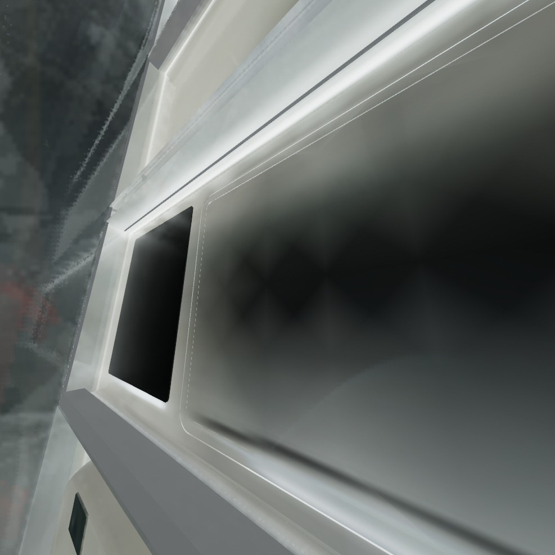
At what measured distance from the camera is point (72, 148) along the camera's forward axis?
0.18 metres

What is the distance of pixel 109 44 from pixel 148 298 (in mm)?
354

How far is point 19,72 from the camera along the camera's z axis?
155 millimetres

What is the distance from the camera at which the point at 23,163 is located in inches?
5.97

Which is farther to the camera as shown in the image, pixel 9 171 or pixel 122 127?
pixel 122 127

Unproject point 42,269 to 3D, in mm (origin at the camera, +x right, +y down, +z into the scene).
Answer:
(-236, -7, 155)

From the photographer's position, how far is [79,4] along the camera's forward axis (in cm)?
20.2

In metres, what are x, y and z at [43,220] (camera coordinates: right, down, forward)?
(-0.241, -0.054, 0.158)

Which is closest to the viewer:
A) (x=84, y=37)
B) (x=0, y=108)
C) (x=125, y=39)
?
(x=0, y=108)

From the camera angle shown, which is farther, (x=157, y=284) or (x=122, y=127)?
(x=122, y=127)

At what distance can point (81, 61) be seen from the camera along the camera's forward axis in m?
0.20

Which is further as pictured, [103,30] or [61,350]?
[103,30]

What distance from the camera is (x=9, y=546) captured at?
126mm

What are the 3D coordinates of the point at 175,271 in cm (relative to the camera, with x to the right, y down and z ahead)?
(-9.3, -0.5, 13.7)

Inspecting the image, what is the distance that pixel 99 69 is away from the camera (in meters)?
0.21

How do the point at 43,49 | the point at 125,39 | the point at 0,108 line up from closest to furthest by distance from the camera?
the point at 0,108 → the point at 43,49 → the point at 125,39

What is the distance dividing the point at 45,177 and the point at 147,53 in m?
0.27

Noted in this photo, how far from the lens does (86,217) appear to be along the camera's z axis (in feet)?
0.61

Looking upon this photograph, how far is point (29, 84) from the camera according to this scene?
6.30 inches

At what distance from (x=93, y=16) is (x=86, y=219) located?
0.886 feet

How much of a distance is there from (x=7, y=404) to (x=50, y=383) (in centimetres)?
2.3

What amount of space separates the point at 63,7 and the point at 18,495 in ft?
1.60

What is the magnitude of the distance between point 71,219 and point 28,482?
0.763 ft
